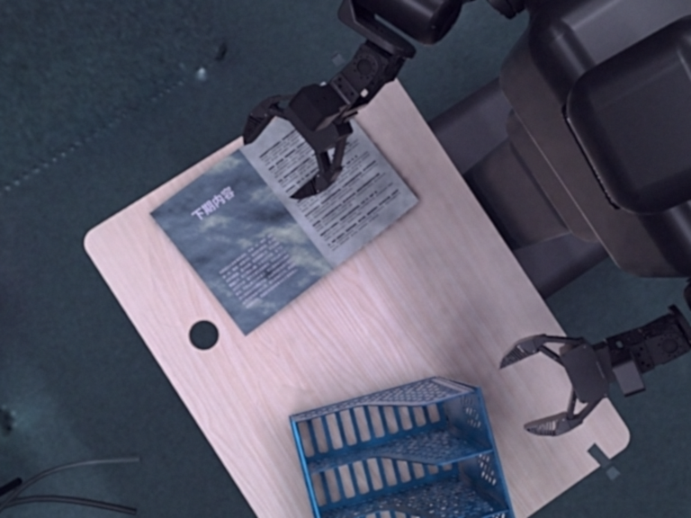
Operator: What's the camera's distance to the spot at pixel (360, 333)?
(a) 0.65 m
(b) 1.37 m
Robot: (b)
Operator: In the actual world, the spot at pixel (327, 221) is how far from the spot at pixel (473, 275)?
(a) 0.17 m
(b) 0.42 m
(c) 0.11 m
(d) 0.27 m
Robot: (d)
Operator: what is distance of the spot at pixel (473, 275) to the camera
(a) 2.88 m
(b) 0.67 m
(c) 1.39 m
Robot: (c)
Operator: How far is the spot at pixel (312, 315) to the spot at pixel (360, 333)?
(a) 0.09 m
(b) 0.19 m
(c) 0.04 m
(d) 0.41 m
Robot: (a)
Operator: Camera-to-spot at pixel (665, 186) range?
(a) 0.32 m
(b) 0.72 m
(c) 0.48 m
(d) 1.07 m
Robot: (b)
